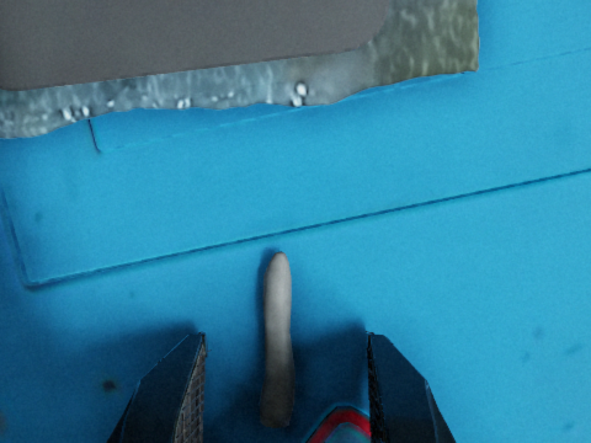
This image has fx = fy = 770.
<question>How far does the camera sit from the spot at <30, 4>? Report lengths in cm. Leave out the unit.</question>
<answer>12.5</answer>
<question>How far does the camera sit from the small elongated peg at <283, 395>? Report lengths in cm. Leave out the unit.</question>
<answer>14.2</answer>
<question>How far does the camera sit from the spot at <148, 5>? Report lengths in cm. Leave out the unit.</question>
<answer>12.5</answer>
